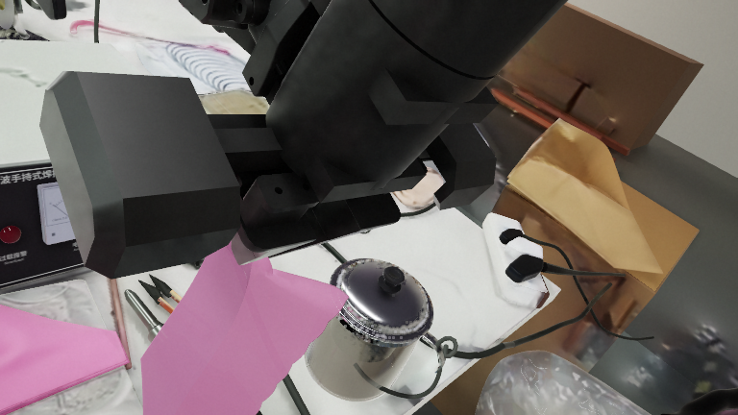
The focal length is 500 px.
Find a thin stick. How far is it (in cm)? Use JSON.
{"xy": [116, 305], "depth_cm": 48.8}
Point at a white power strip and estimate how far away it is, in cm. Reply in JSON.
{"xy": [524, 266], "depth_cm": 72.1}
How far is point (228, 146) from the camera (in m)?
0.164
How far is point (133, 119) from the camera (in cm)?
14.2
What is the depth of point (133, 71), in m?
0.639
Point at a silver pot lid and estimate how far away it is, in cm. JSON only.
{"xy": [382, 299], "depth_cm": 46.2}
